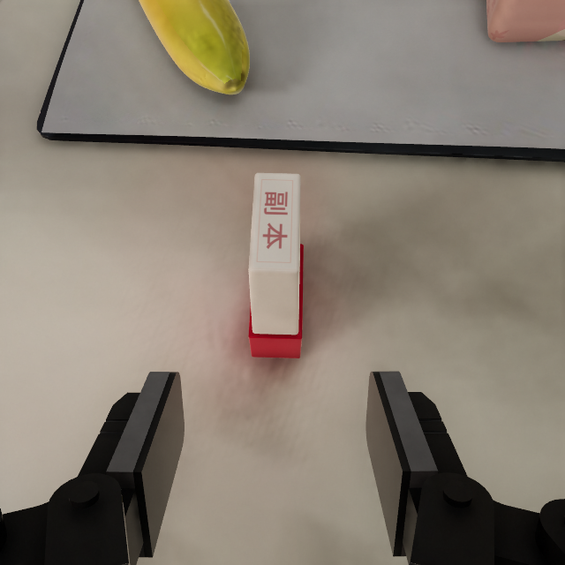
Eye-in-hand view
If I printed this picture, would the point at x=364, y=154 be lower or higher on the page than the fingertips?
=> Higher.
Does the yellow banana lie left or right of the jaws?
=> Left.
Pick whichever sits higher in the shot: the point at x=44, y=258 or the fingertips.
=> The point at x=44, y=258.
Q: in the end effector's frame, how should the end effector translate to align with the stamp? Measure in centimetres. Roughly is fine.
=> 0cm right and 3cm up.
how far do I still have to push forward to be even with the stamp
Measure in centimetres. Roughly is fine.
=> 2cm.
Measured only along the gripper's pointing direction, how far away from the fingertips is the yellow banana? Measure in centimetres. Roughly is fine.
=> 13cm.
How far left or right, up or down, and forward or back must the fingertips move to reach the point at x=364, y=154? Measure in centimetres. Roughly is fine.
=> 4cm right, 4cm up and 13cm forward.
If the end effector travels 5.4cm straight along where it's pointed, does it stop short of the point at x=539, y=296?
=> Yes.
